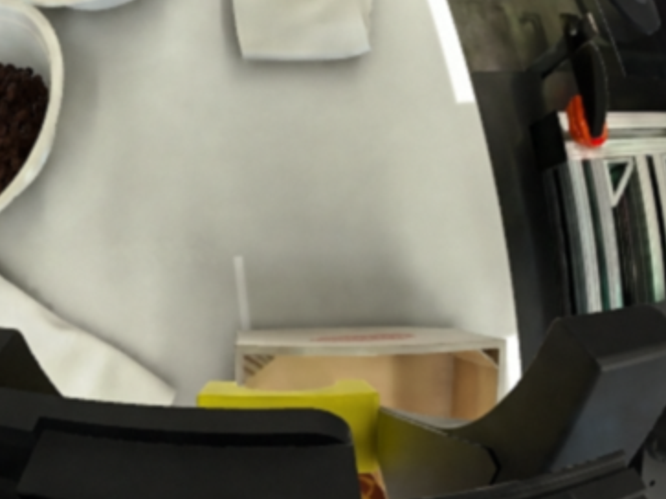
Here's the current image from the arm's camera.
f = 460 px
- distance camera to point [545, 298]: 13 inches
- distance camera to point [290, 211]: 11 inches
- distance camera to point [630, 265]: 13 inches
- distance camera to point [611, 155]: 12 inches
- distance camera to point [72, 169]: 10 inches
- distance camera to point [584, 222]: 12 inches
